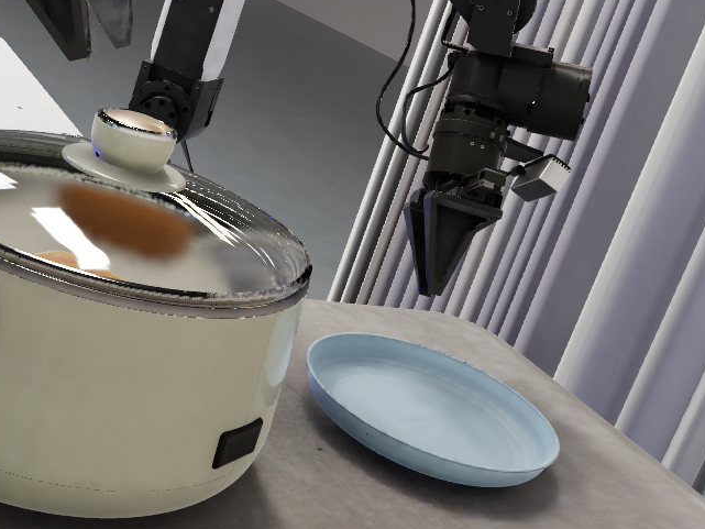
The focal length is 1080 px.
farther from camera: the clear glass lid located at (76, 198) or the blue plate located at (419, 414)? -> The blue plate, I'd say.
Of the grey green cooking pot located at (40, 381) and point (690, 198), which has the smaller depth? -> The closer one is the grey green cooking pot located at (40, 381).
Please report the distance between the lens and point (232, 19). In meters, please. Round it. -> It's about 0.93 meters away.
